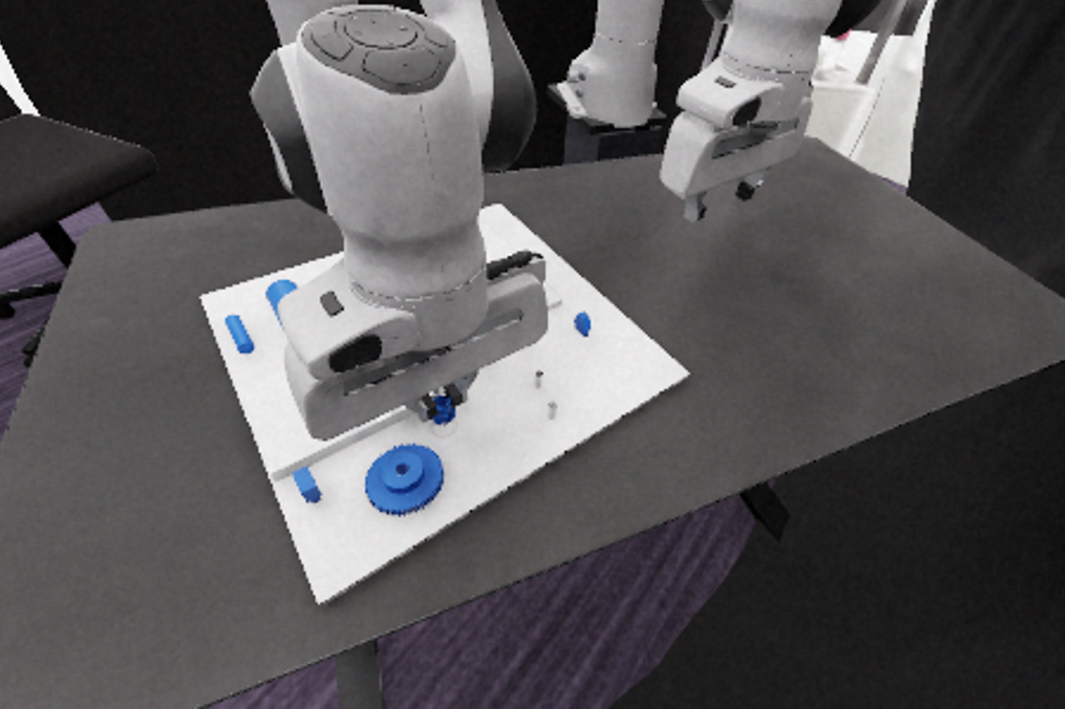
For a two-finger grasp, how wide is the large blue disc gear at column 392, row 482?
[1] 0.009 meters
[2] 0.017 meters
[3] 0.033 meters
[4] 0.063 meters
[4] 0.063 meters
